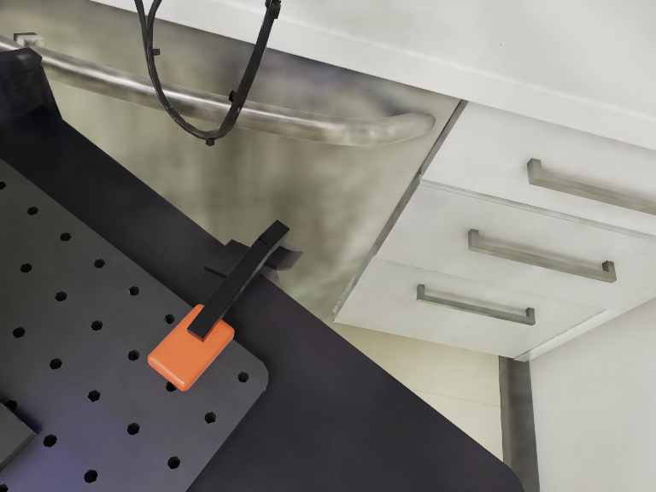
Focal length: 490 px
The distance from the camera to the drawer at pixel <573, 265> comes out to 741mm.
The estimated depth of pixel <257, 289> from the camera is 301mm.
By my estimate, pixel <197, 330> is 250mm from the camera.
The depth of pixel <42, 279> is 260mm.
The real-world distance between pixel <396, 117> and the drawer at pixel <573, 265> is approximately 397mm.
The distance between the lens and pixel <170, 347> is 250mm.
